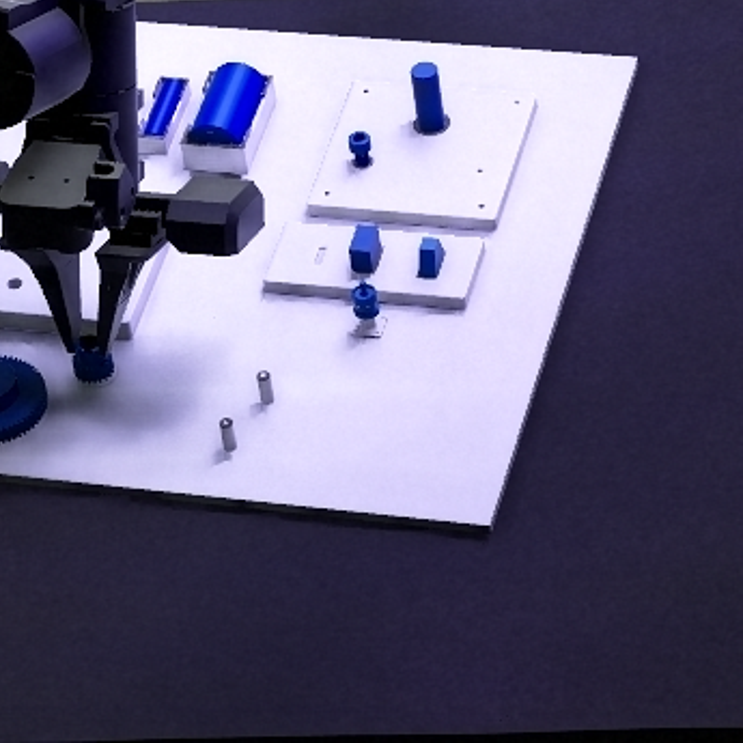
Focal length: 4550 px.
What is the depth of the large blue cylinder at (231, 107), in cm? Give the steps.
Physical size ≈ 3.1 cm
Edges: (205, 97), (253, 117)
Apparent size = √((253 − 205)² + (117 − 97)²) = 52 px
Depth = focal length × physical size ÷ apparent size = 4550 × 3.1 ÷ 52 = 271.2 cm
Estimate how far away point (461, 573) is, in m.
2.379
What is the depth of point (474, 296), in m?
2.526
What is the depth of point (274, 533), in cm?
242.3
